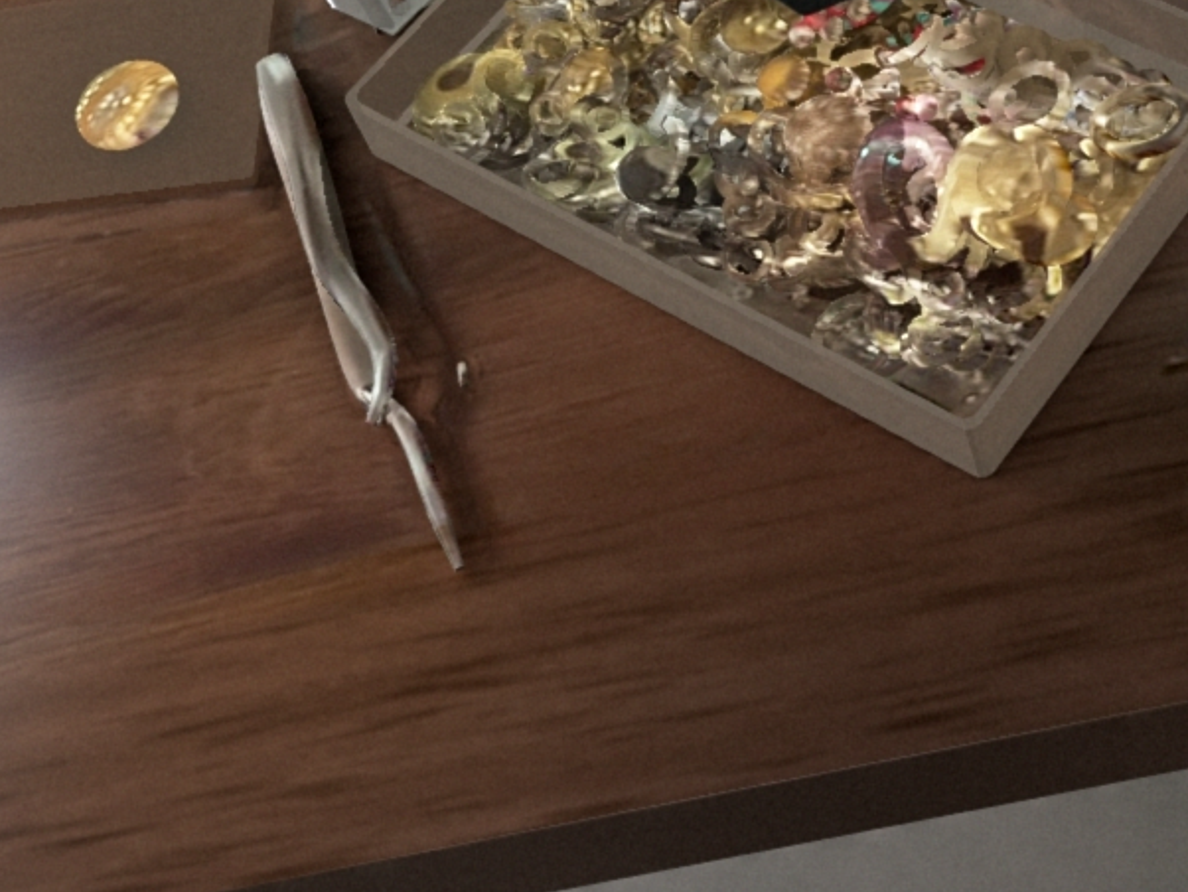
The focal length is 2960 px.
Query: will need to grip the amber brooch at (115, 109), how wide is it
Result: about 21mm
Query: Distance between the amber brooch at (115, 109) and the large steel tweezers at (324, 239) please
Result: about 61mm
